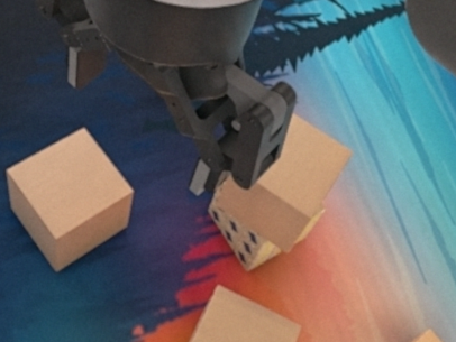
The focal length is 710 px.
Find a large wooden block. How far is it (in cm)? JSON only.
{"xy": [47, 186], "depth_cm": 47.1}
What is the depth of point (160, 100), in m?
0.597
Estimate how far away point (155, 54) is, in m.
0.284
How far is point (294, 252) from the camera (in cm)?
54.8
